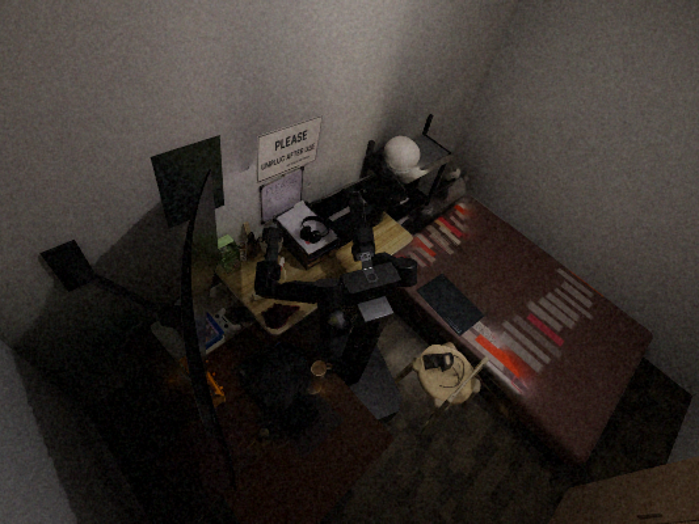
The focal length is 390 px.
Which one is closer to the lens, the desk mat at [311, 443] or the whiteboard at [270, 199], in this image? the desk mat
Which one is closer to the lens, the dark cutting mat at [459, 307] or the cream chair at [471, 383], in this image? the cream chair
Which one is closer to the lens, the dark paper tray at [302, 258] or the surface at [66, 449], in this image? the surface at [66, 449]
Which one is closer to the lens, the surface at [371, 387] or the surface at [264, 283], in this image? the surface at [264, 283]
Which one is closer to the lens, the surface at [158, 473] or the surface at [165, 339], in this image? the surface at [158, 473]
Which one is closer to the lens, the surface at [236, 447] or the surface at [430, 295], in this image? the surface at [236, 447]
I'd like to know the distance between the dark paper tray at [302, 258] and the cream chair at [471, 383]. about 132 centimetres
